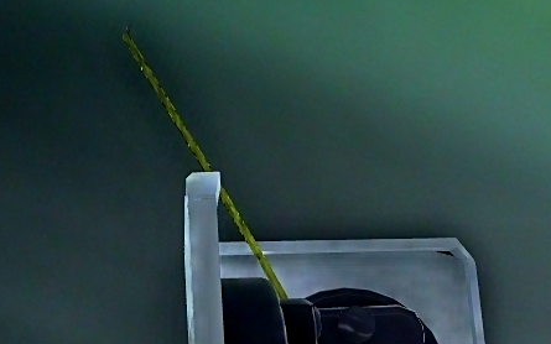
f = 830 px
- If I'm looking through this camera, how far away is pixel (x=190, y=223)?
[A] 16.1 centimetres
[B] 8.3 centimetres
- [A]
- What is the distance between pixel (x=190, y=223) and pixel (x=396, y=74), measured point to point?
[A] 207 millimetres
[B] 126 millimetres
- [B]
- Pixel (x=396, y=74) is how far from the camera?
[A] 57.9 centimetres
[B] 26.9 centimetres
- [B]
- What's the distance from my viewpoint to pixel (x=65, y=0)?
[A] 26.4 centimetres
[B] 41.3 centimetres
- [A]
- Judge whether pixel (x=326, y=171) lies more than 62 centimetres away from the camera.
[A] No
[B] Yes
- [A]
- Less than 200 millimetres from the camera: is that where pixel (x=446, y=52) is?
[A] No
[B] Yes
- [A]
